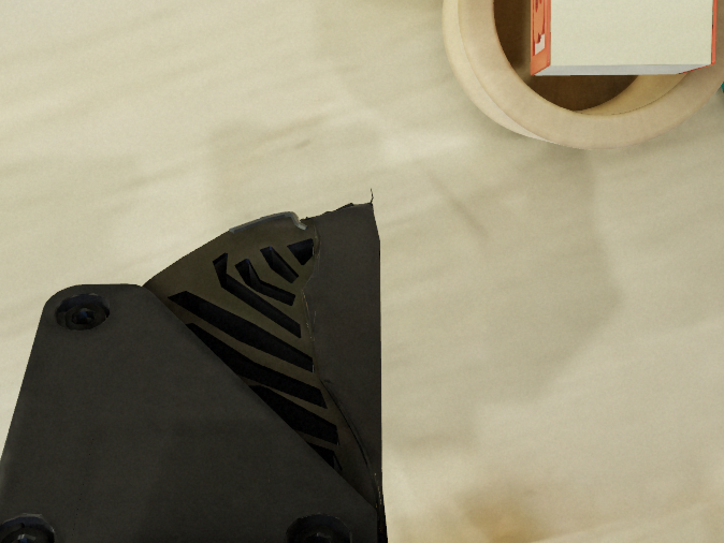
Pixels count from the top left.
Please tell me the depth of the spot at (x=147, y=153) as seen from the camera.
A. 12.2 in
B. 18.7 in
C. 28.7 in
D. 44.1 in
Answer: A. 12.2 in
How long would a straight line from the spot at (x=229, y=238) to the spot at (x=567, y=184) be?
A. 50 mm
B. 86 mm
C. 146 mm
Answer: C. 146 mm
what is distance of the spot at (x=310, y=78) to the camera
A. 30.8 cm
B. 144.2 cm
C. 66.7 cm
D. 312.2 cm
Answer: A. 30.8 cm
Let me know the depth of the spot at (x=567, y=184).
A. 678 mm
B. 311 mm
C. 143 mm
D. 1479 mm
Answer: B. 311 mm
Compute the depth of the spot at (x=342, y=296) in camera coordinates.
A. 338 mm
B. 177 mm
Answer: B. 177 mm
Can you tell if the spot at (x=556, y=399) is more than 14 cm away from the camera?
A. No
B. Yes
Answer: B. Yes
